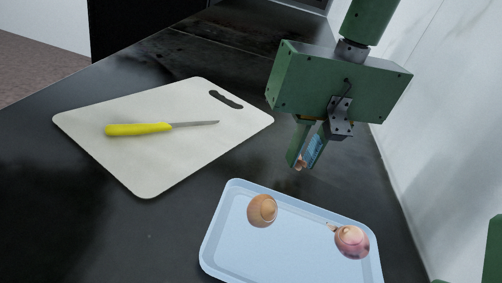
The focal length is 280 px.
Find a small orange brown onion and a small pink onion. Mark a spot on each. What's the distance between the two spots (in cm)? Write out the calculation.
Small orange brown onion: pixel (261, 212), depth ≈ 29.8 cm
Small pink onion: pixel (354, 240), depth ≈ 29.7 cm
Gap across the image ≈ 10.4 cm
Depth gap = 29.8 - 29.7 = 0.1 cm
Total distance = sqrt(gap across the image^2 + depth gap^2) = sqrt(10.4^2 + 0.1^2) = 10.4 cm
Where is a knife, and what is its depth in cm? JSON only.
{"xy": [112, 130], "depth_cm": 38.1}
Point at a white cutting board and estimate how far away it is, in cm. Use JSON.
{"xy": [131, 160], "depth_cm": 35.7}
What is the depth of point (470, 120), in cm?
33.4
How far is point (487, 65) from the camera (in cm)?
33.4
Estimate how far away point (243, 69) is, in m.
0.714
